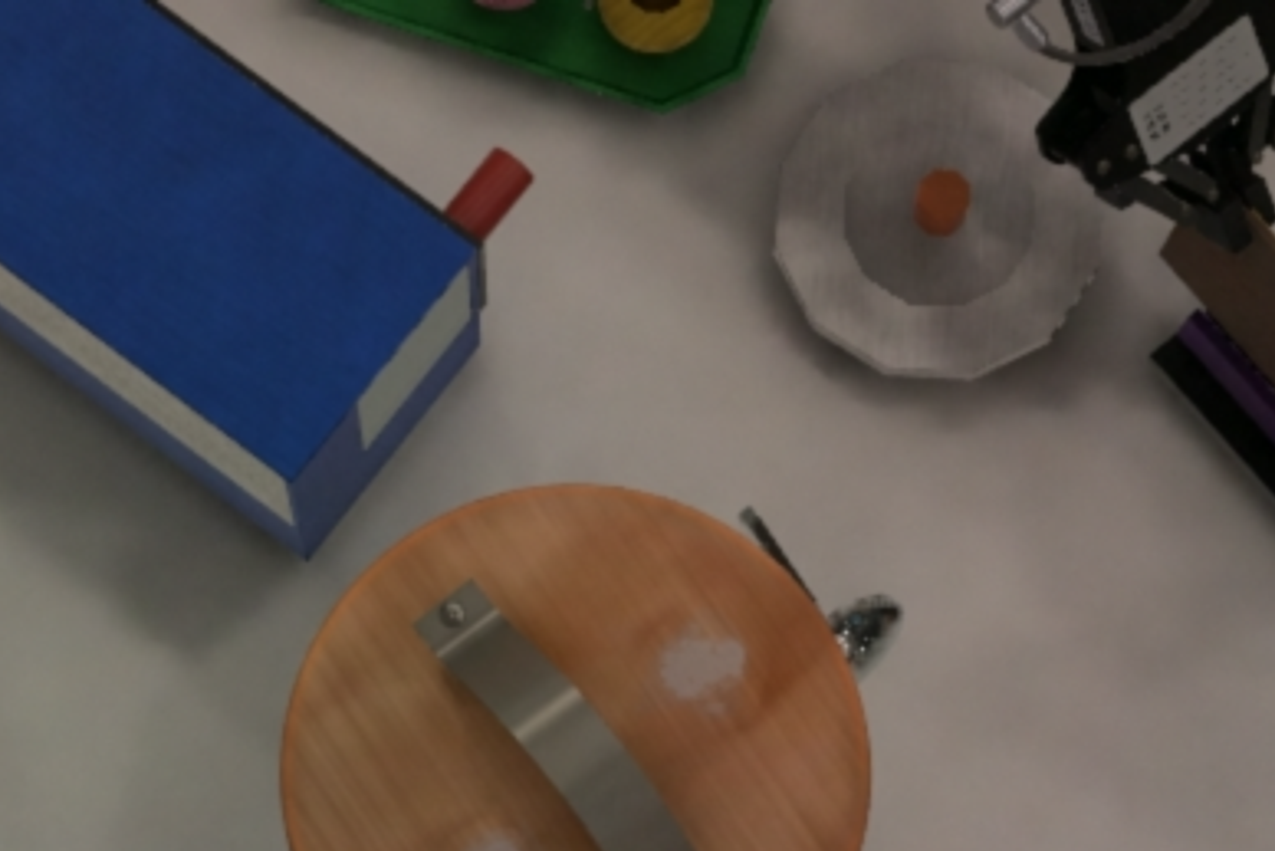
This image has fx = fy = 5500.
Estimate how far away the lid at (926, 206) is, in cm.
175.9
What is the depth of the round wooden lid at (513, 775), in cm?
140.8
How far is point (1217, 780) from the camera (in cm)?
171.4
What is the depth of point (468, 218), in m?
1.653
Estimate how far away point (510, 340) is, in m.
1.757
